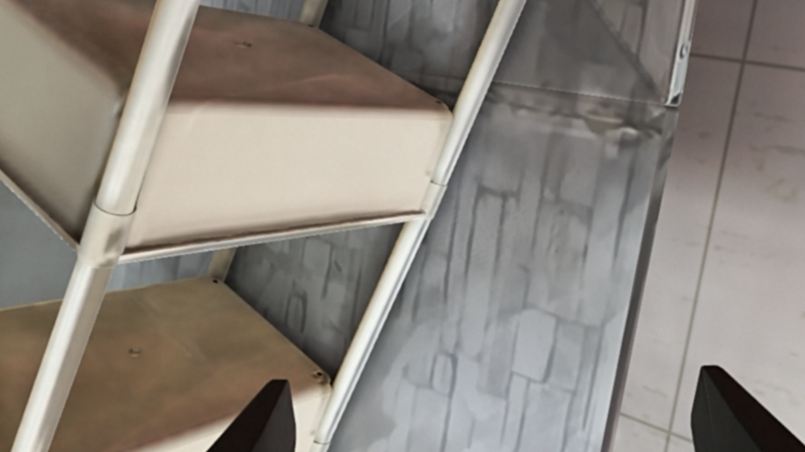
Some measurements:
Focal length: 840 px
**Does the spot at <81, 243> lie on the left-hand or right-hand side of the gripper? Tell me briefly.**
Left, judging by the image.

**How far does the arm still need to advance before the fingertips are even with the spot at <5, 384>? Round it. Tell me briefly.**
9 inches more.

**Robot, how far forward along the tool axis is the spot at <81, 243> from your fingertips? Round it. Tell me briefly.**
Roughly 7 inches.

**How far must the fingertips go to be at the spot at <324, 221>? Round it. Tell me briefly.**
Close to 14 inches.

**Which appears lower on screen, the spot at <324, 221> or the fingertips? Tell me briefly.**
The fingertips are lower in the photo.

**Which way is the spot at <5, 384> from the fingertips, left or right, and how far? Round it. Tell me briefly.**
Should be 11 inches to the left.

